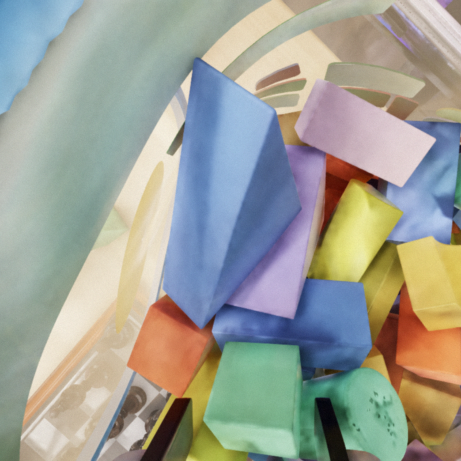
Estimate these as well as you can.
Q: From this photo, how wide is the green cube?
A: 44 mm
Q: Report the depth value at the pale pink block at [393, 149].
A: 139 mm
Q: Find the real distance, not the image one, between the green cube at [250, 410] and the blue toy block at [254, 197].
A: 87 mm
Q: Identify the one closer to the camera: the green cube or the blue toy block at [254, 197].
A: the blue toy block
Q: Sanity check: how long is the pale pink block at [393, 149] really?
A: 66 mm
